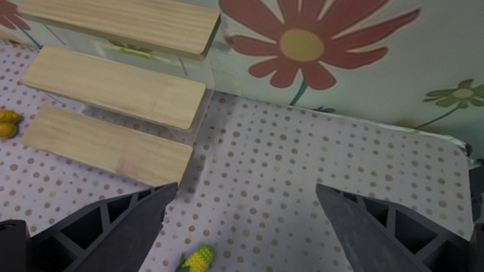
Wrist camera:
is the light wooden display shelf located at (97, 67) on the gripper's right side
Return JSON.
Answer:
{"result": false}
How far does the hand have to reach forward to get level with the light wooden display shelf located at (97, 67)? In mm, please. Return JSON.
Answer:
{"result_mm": 156}
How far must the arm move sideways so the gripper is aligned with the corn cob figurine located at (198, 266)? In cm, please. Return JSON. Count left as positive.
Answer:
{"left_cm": 5.2}
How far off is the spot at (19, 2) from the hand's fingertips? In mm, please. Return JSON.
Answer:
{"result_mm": 386}
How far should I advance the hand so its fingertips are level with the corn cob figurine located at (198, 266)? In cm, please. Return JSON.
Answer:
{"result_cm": 10.5}
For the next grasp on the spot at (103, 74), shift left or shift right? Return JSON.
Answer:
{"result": "left"}
